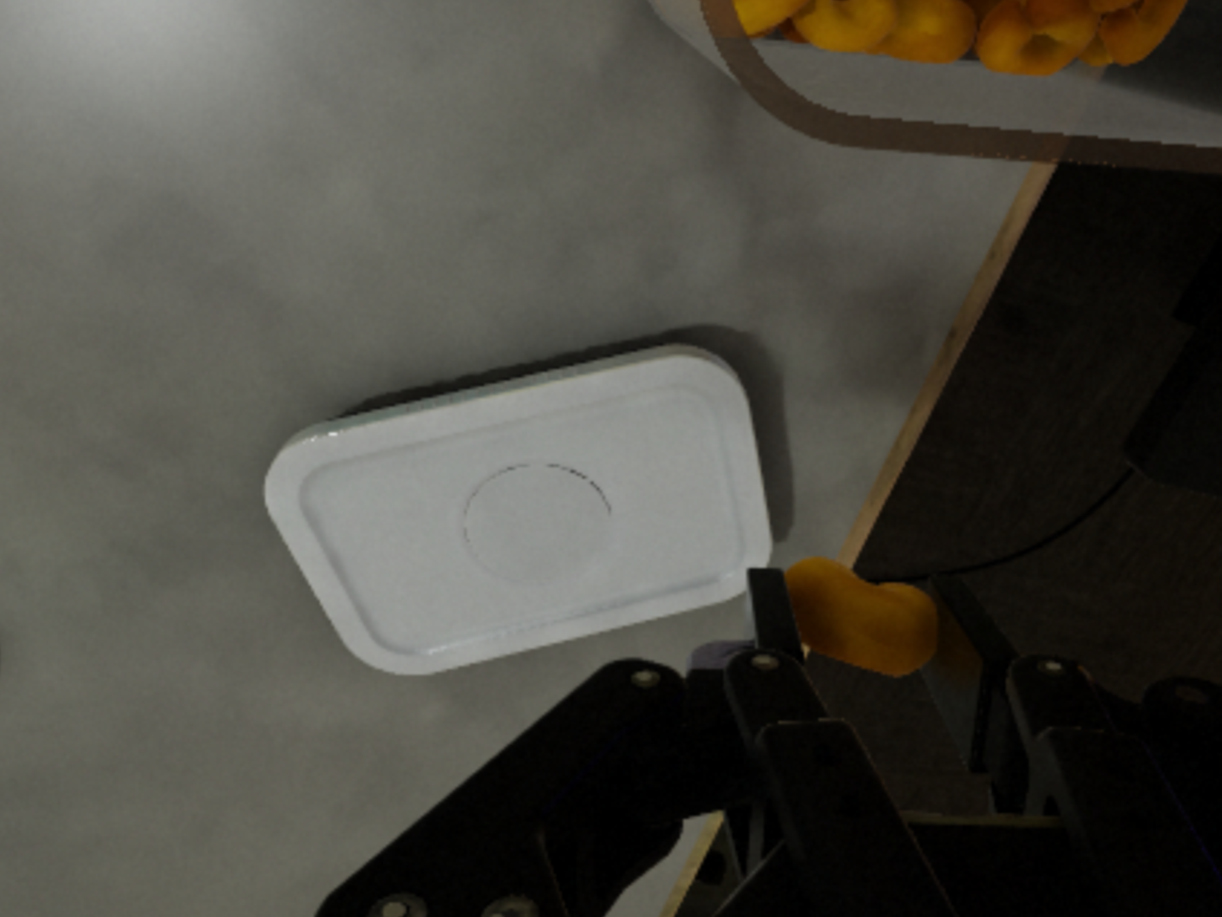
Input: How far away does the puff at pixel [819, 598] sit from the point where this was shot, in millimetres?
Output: 157 millimetres
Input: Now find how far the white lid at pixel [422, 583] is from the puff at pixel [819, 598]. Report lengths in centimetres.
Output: 18 centimetres
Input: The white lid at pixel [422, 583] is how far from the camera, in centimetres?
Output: 28 centimetres
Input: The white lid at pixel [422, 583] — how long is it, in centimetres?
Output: 16 centimetres
